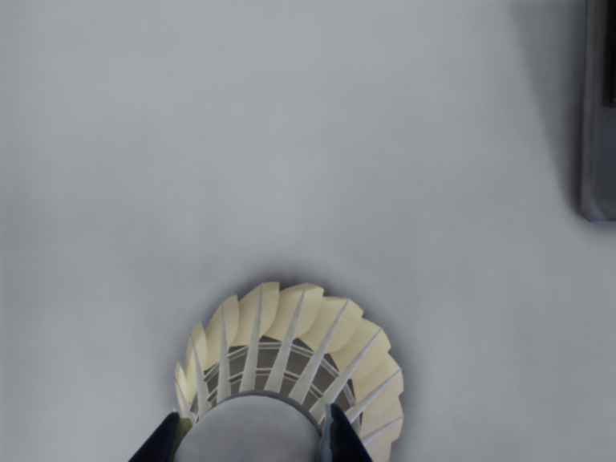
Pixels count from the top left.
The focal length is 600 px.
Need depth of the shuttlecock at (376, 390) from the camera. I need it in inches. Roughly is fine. Somewhere near 6 in.
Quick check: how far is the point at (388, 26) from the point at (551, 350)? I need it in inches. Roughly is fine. Looks like 4 in.
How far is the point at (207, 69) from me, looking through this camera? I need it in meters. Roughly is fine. I'd say 0.20 m.
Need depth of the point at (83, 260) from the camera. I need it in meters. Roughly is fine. 0.19 m, roughly.
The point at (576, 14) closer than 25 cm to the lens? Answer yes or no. Yes
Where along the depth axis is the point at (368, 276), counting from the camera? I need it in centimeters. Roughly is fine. The point at (368, 276) sits about 18 cm away.
